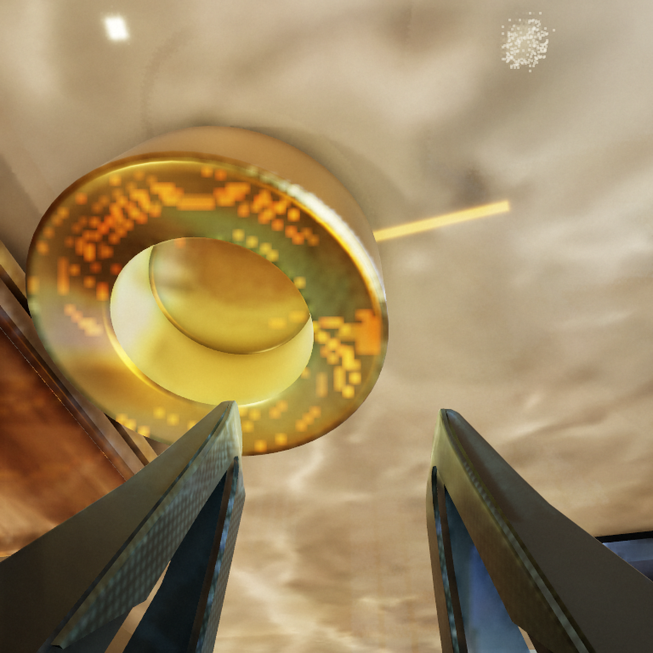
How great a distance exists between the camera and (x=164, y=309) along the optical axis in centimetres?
15.5

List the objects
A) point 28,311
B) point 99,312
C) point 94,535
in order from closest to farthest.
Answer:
point 94,535
point 99,312
point 28,311

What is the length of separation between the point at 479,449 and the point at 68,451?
0.165m

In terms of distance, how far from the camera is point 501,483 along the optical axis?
0.069 metres

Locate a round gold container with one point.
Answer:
(149, 307)

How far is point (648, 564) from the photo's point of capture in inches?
8.33

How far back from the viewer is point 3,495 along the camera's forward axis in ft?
0.641

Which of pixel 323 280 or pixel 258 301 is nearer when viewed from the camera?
pixel 323 280

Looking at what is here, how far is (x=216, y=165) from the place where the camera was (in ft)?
0.318

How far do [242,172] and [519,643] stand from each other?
0.104 metres

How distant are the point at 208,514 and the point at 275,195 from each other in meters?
0.069

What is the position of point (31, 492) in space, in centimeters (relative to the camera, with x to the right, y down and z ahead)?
(-12.9, 7.3, 19.3)

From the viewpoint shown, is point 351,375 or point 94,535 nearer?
point 94,535

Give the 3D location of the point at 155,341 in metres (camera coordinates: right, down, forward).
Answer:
(-0.057, 0.005, 0.146)

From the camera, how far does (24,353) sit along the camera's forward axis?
0.459ft

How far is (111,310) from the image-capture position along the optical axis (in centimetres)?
12.5

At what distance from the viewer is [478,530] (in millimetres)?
66

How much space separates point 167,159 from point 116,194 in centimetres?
1.6
